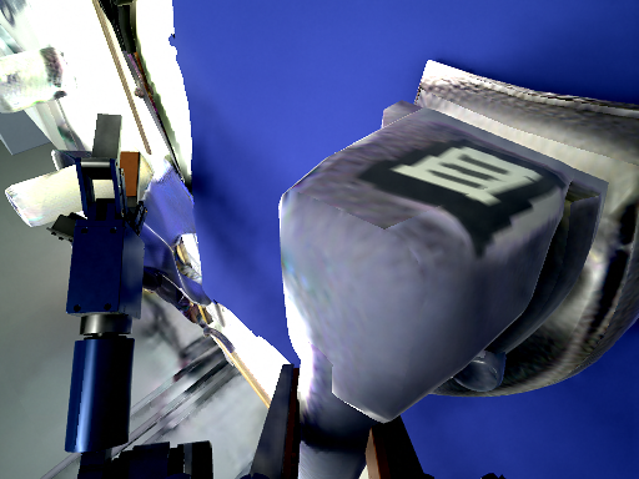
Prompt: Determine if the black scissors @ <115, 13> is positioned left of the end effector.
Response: Yes.

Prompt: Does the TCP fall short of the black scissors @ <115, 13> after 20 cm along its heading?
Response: Yes.

